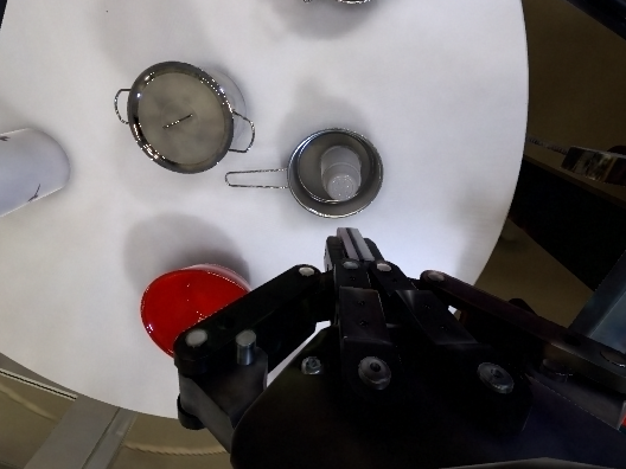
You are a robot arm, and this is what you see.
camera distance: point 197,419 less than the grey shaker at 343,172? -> yes
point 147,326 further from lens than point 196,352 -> yes
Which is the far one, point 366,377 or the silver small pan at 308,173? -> silver small pan at 308,173
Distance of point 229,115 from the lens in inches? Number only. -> 10.1
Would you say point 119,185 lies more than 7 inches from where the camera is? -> yes
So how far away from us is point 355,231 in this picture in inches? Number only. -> 6.4
